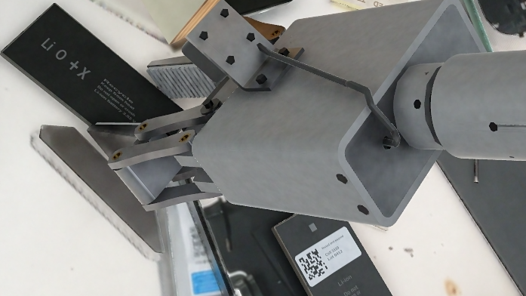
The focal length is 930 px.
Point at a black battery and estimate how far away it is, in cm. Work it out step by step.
Pixel: (72, 78)
Opposite edges: (68, 109), (115, 52)
Span in pixels = √((115 - 68)² + (109 - 52)²) = 74 px
Actual span ≈ 4.4 cm
Depth = focal length · actual span / span in pixels = 930 · 4.4 / 74 = 55.3 cm
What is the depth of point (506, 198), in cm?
61.9
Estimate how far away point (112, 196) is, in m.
0.508
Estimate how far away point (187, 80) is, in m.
0.513
